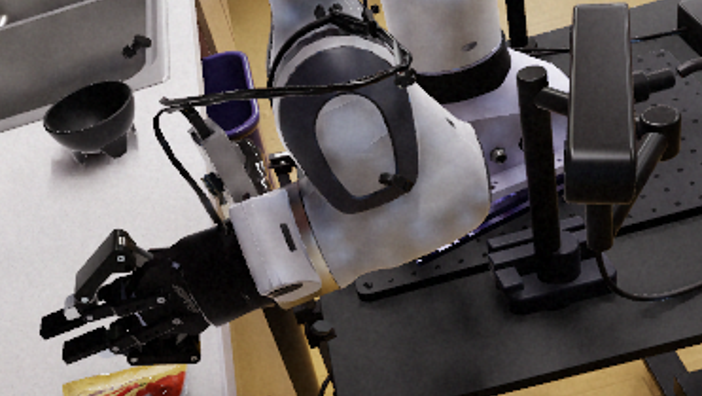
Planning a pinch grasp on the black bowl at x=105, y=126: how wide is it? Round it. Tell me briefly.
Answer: A grasp on the black bowl at x=105, y=126 requires a jaw opening of about 4in.
